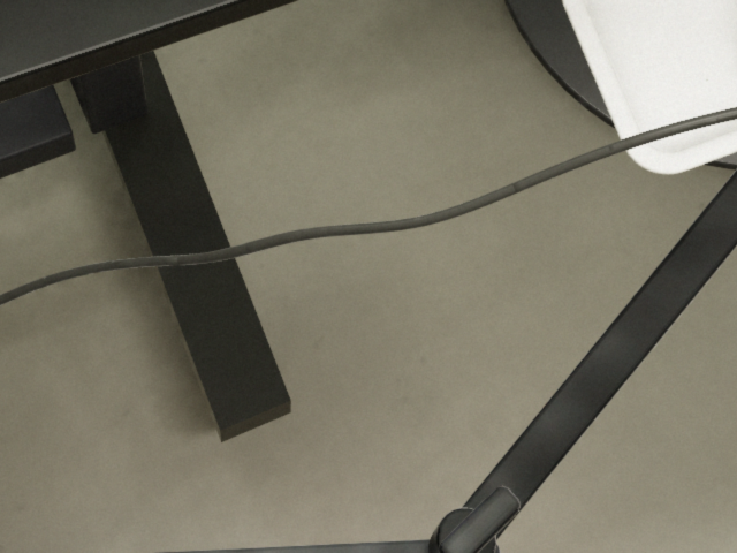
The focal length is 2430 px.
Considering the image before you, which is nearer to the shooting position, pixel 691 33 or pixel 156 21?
pixel 156 21

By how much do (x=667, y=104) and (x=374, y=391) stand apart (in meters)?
0.75

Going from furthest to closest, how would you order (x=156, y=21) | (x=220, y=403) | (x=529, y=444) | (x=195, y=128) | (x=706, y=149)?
(x=195, y=128) > (x=220, y=403) > (x=706, y=149) > (x=156, y=21) > (x=529, y=444)

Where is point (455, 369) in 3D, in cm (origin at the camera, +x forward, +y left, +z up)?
(207.1, -7.4, -7.9)

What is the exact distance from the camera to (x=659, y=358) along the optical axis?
6.823 ft

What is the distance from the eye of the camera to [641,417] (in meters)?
2.06

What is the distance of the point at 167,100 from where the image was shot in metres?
2.02

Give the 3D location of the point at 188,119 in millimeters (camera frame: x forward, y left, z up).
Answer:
(2131, 158, 138)

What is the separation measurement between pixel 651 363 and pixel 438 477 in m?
0.21

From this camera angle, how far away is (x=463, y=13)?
2.17m

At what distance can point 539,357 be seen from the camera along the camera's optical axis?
2076mm

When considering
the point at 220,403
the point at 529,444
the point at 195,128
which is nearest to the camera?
the point at 529,444

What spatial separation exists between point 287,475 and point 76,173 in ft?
1.06

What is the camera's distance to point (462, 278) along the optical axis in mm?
2095

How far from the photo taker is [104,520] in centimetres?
202.0

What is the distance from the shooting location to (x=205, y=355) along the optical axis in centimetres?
195.4

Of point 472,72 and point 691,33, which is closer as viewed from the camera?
point 691,33

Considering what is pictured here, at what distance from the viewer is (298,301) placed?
208.4 cm

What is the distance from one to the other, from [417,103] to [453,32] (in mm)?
75

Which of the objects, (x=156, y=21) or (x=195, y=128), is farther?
(x=195, y=128)

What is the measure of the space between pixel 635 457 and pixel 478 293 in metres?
0.19

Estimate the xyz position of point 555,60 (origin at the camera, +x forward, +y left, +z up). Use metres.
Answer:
(2.146, -0.165, 0.190)

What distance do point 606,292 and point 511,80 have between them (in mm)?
210
